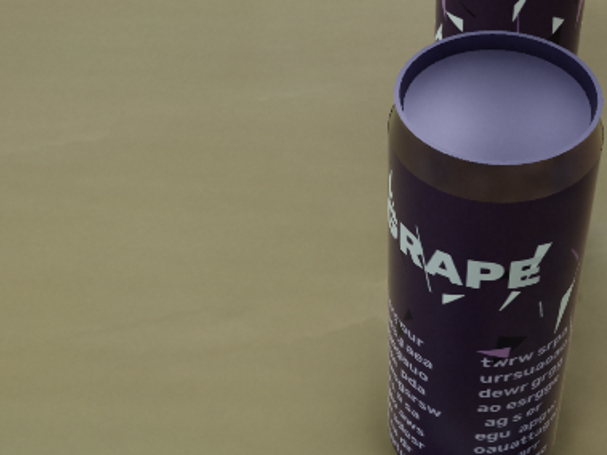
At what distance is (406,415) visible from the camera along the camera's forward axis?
339 millimetres

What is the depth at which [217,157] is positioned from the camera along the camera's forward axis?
459 mm

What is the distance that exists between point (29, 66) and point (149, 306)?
14.3cm

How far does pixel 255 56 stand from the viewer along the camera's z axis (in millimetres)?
500

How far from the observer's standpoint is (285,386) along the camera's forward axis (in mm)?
385

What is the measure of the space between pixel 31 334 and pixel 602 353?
183 millimetres

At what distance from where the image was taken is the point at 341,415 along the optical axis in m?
0.377

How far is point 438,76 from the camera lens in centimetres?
28.6

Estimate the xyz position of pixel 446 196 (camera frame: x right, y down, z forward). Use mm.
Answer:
(31, -7, 269)

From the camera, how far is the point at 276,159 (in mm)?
457

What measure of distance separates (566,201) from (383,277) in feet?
0.488

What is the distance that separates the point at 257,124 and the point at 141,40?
74 mm

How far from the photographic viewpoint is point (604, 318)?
0.398m

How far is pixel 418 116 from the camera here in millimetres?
277

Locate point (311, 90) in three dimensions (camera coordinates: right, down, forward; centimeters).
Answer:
(0.3, -5.4, 48.3)

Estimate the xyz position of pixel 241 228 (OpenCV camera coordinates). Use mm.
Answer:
(-22, 0, 433)
